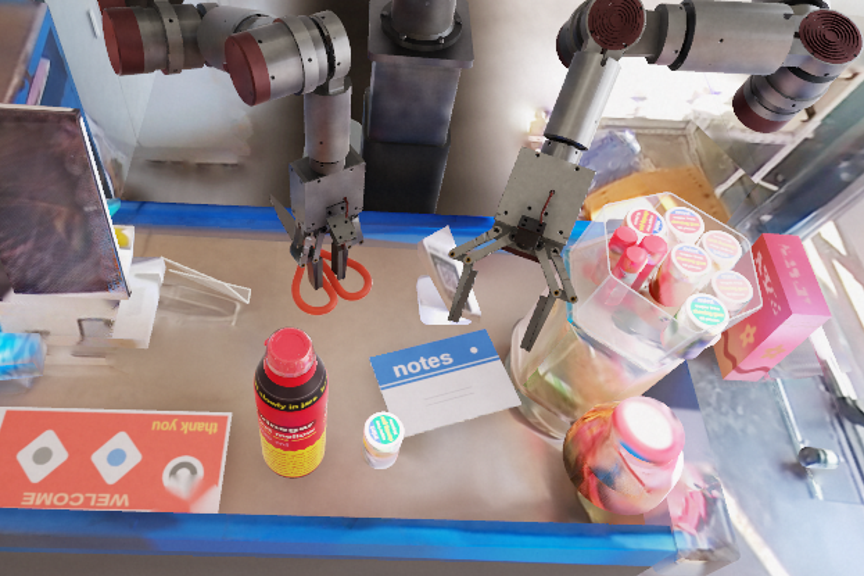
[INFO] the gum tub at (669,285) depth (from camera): 33.7 inches
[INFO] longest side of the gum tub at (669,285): 3.3 inches
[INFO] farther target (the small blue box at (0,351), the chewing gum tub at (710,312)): the small blue box
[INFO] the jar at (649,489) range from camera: 34.2 inches
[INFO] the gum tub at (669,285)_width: 2.0 inches
